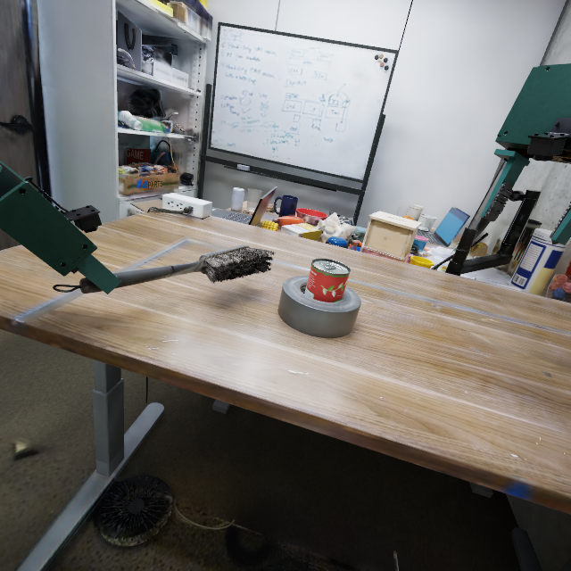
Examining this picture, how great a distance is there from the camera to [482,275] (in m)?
1.384

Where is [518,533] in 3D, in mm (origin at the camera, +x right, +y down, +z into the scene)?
(825, 879, 1214)

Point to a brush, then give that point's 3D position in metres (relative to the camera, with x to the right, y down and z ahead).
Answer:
(213, 265), at (-0.112, -0.031, 0.533)

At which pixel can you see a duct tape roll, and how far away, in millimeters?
[309, 322], 549 millimeters

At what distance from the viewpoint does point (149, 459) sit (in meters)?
1.249

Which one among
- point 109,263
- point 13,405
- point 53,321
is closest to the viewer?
point 53,321

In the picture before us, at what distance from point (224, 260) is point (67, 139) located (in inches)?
75.57

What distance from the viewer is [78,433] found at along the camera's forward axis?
1294 millimetres

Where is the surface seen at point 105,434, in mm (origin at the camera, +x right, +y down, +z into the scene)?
(-549, 454, 1049)

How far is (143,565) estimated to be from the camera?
0.960 metres

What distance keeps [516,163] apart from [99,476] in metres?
1.379

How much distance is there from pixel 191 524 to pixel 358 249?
108.4 centimetres

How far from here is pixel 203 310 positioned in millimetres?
568

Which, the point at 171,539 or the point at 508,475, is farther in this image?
the point at 171,539

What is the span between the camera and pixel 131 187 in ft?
6.641

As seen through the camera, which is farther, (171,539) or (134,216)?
(171,539)

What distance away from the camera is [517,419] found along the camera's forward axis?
1.510ft

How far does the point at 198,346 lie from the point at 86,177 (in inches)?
76.08

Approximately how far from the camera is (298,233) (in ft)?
4.267

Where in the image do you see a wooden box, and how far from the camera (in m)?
(382, 229), 1.111 m

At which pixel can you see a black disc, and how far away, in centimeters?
(143, 506), 107.9 centimeters
